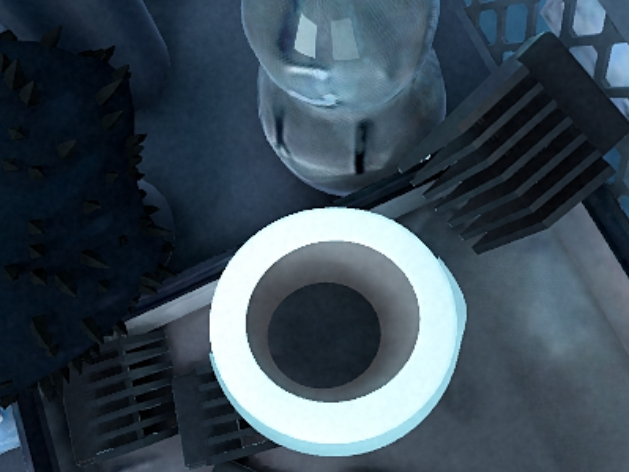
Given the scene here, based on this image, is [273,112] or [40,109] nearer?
[40,109]

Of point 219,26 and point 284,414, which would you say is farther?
point 219,26

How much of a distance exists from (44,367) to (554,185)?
16.6 centimetres

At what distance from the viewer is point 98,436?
0.646 ft

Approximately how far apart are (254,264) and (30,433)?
0.388 ft

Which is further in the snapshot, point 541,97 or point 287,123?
point 287,123

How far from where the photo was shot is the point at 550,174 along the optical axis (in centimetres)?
18.5

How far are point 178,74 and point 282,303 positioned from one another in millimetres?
128

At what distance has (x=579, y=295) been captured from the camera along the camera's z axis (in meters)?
0.230

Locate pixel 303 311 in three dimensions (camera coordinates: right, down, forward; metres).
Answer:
(-0.005, 0.033, 0.231)

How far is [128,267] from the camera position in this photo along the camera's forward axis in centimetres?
15.1

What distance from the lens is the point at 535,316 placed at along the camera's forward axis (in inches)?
9.00

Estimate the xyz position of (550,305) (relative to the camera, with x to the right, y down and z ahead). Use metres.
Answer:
(0.099, 0.029, 0.229)

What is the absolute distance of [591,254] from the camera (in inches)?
8.71

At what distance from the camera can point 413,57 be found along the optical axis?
6.35 inches

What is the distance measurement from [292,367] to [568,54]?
0.157 meters

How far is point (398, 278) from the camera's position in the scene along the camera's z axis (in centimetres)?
16.0
